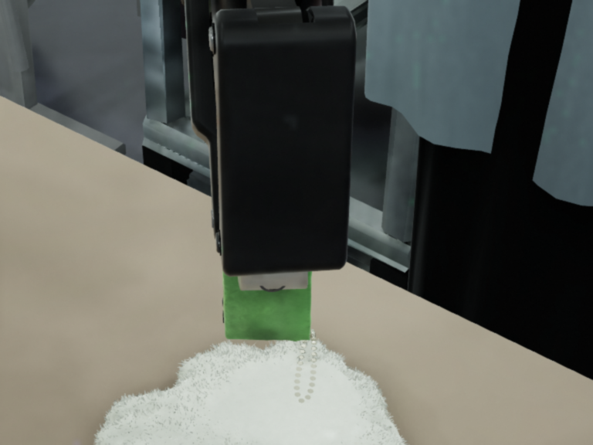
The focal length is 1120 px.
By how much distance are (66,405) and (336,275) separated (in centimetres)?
12.6

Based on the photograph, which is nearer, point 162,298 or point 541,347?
point 162,298

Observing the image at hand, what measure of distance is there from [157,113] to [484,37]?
91.5 centimetres

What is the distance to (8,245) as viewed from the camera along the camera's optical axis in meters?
0.484

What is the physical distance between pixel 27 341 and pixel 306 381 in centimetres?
12.4

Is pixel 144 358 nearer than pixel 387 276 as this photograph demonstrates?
Yes

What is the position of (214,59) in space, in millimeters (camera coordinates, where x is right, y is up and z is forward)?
(-17, 33, 229)

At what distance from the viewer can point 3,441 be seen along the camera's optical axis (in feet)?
1.306

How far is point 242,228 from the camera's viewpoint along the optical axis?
9.25 inches

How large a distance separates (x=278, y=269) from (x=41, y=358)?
0.215 meters

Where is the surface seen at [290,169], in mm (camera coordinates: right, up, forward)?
(-1, 11, 229)

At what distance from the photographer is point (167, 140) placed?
6.203 ft

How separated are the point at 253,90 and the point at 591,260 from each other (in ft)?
3.100

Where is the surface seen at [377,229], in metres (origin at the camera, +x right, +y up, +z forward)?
(0.123, -0.010, 1.695)

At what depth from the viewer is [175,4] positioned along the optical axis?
175.9 cm

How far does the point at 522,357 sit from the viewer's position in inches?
17.17

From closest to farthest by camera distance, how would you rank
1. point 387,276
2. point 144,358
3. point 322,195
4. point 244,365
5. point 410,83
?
point 322,195, point 244,365, point 144,358, point 410,83, point 387,276

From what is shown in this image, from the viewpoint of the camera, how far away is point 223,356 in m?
0.392

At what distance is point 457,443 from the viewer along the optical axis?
40.1cm

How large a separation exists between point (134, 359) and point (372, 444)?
11.1cm

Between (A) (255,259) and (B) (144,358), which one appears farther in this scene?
(B) (144,358)

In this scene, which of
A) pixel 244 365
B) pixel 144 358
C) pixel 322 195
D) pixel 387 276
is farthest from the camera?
pixel 387 276

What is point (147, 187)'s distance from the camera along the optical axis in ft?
1.705
